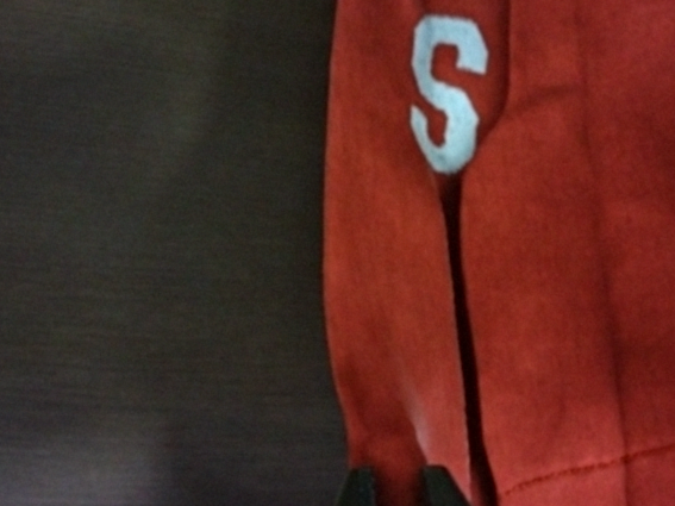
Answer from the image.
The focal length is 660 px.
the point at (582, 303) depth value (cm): 17.9
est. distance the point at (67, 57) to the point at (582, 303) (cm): 15.7
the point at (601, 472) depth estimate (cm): 16.5
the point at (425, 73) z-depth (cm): 18.8
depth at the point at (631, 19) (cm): 20.7
